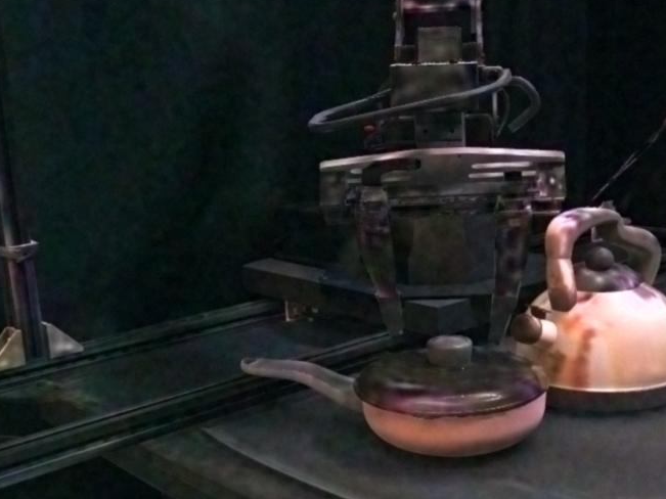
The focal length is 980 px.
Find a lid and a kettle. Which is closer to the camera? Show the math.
Lid: at (435, 393), depth ≈ 55.7 cm
Kettle: at (591, 338), depth ≈ 63.0 cm
Compare the depths: 55.7 < 63.0
Closer: lid
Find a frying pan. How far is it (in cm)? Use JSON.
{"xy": [420, 438], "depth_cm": 56.0}
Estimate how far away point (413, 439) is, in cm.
56.2
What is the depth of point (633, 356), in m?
0.628
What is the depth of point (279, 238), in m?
0.962
